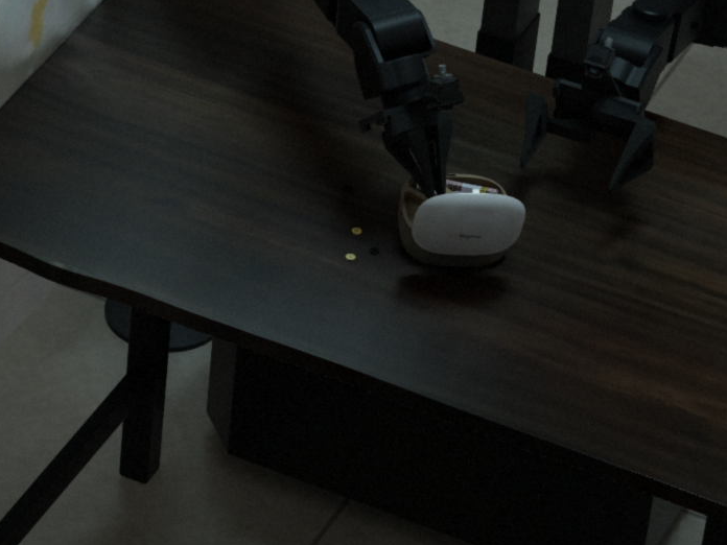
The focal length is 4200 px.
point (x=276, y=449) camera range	530 centimeters
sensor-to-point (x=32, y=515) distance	500 centimeters
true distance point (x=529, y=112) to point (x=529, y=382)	34 centimeters
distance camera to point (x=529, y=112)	454 centimeters
